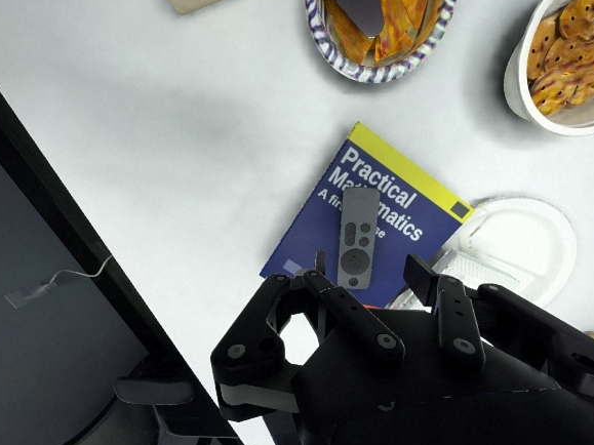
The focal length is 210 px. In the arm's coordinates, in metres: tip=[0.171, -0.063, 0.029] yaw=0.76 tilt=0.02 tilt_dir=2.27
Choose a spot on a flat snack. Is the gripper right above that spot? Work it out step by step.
Flat snack: at (572, 28)
Going straight down, the gripper lands at: (348, 228)
Gap right in the picture ≈ 0.210 m
Gap up in the picture ≈ 0.213 m
Picture right, in the arm's axes = (cos(yaw), sin(yaw)) = (cos(0.76), sin(0.76)) = (0.725, 0.689)
Picture up, in the arm's axes = (-sin(yaw), cos(yaw)) = (-0.689, 0.725)
Move = gap right * picture right + gap up * picture up = 0.210 * (0.725, 0.689) + 0.213 * (-0.689, 0.725) = (0.005, 0.299) m
Goal = tip + move = (0.171, -0.063) + (0.005, 0.299) = (0.176, 0.236) m
Distance to move = sqrt(0.005^2 + 0.299^2) = 0.299 m
Lined up (within 0.02 m)? 0.299 >= 0.02, so no
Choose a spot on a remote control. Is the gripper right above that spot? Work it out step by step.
Remote control: at (360, 254)
Going straight down, the gripper lands at: (348, 228)
Gap right in the picture ≈ 0.019 m
Gap up in the picture ≈ -0.036 m
Picture right, in the arm's axes = (cos(yaw), sin(yaw)) = (cos(0.76), sin(0.76)) = (0.725, 0.689)
Picture up, in the arm's axes = (-sin(yaw), cos(yaw)) = (-0.689, 0.725)
Move = gap right * picture right + gap up * picture up = 0.019 * (0.725, 0.689) + (-0.036) * (-0.689, 0.725) = (0.039, -0.013) m
Goal = tip + move = (0.171, -0.063) + (0.039, -0.013) = (0.210, -0.076) m
Distance to move = sqrt(0.039^2 + (-0.013)^2) = 0.041 m
Lined up (within 0.02 m)? 0.041 >= 0.02, so no
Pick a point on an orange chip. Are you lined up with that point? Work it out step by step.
Orange chip: at (399, 46)
Going straight down, the gripper lands at: (348, 228)
Gap right in the picture ≈ 0.044 m
Gap up in the picture ≈ 0.203 m
Picture right, in the arm's axes = (cos(yaw), sin(yaw)) = (cos(0.76), sin(0.76)) = (0.725, 0.689)
Picture up, in the arm's axes = (-sin(yaw), cos(yaw)) = (-0.689, 0.725)
Move = gap right * picture right + gap up * picture up = 0.044 * (0.725, 0.689) + 0.203 * (-0.689, 0.725) = (-0.108, 0.177) m
Goal = tip + move = (0.171, -0.063) + (-0.108, 0.177) = (0.063, 0.114) m
Distance to move = sqrt((-0.108)^2 + 0.177^2) = 0.207 m
Lined up (within 0.02 m)? 0.207 >= 0.02, so no
